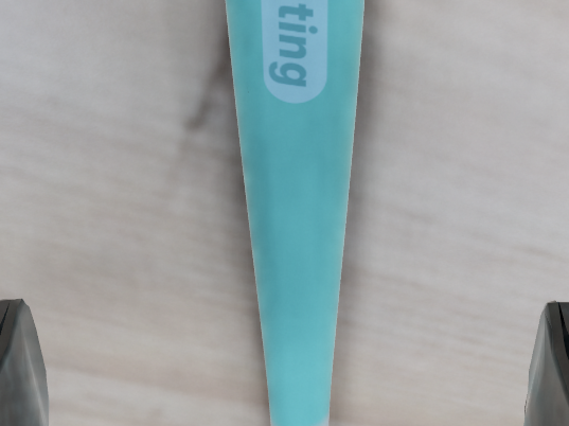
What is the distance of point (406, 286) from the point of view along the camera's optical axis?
16.5 centimetres

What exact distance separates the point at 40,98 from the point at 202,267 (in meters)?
0.034

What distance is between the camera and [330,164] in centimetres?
13.8

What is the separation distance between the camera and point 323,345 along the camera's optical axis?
162mm

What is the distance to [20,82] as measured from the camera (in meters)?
0.141

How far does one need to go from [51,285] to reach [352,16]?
2.54 inches

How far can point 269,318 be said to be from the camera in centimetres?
15.8

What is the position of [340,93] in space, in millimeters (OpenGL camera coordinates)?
(6, 13, -131)

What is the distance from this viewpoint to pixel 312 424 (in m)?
0.174

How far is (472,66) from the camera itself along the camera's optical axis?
0.454ft

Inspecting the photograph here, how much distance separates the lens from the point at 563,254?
0.524 feet

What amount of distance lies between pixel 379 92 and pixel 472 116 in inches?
0.47

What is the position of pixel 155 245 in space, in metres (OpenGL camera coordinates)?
(-0.017, -0.004, -0.160)

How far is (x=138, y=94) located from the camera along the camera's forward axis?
14.2cm

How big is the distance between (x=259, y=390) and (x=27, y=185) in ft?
0.168

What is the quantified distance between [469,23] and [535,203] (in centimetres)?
3.0

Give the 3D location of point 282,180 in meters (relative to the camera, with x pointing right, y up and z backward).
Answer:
(0.000, 0.004, -0.139)
